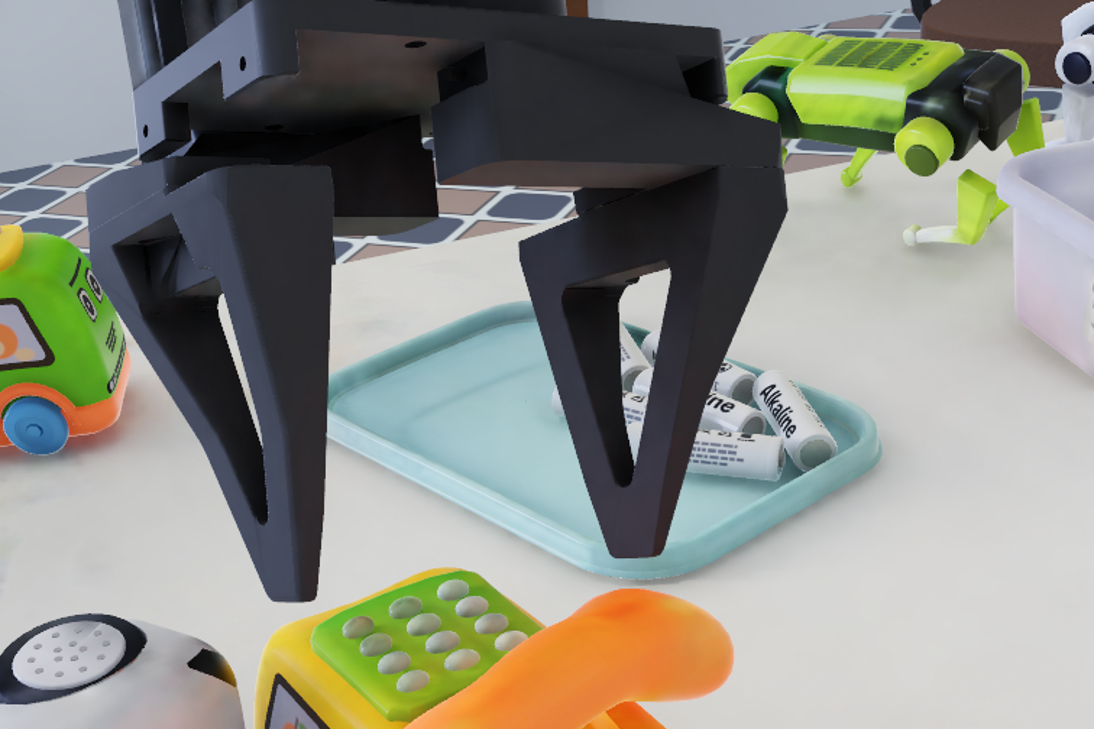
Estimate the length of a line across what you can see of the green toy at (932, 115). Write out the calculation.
Physical span ≈ 12.1 cm
Opposite edges: (732, 104), (1041, 122)
Span in pixels = √((1041 - 732)² + (122 - 104)²) = 310 px
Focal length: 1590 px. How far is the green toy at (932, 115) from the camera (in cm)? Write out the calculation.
Distance from the camera = focal length × physical span / span in pixels = 1590 × 12.1 / 310 = 62.1 cm
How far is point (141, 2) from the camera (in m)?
0.929
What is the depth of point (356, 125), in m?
0.334
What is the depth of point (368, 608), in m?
0.335
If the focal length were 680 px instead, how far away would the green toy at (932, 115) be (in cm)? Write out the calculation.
Distance from the camera = focal length × physical span / span in pixels = 680 × 12.1 / 310 = 26.5 cm
